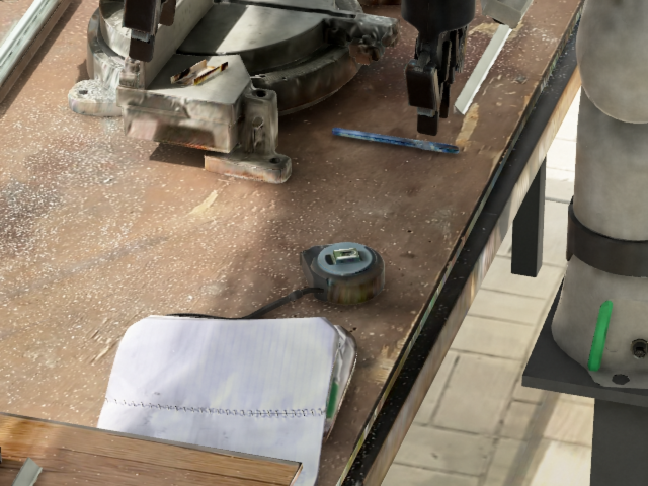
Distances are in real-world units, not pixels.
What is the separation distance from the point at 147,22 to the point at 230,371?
0.324m

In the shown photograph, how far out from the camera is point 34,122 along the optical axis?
2.695m

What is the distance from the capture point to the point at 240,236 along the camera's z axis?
8.185ft

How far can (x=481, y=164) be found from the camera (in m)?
2.608

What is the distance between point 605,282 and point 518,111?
0.509 meters

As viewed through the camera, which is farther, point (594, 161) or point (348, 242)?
point (348, 242)

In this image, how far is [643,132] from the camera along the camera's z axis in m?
2.168

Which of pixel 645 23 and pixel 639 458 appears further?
pixel 639 458

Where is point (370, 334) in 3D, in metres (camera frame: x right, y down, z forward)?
(0.043, 0.086, 2.346)

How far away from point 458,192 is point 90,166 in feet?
1.260

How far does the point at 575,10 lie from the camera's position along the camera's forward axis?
9.518ft

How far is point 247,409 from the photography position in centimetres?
222.2

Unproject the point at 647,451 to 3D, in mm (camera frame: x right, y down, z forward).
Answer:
(297, 191, 2312)

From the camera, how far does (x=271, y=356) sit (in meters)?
2.292

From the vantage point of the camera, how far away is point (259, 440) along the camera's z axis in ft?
7.175

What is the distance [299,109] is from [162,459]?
720mm

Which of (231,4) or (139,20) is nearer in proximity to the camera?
(139,20)
